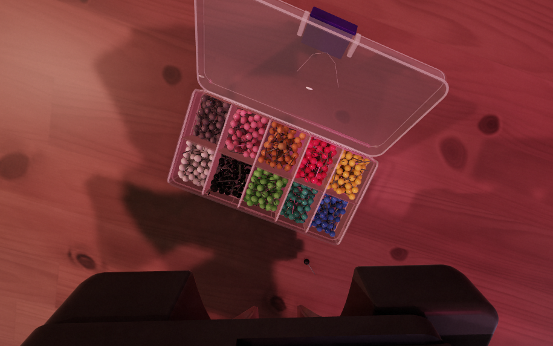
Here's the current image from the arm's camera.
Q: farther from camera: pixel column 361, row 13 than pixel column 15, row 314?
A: No
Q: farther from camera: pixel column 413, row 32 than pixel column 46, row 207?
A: No
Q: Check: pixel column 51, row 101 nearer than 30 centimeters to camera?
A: Yes
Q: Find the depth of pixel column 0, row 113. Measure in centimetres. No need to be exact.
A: The depth is 19 centimeters.
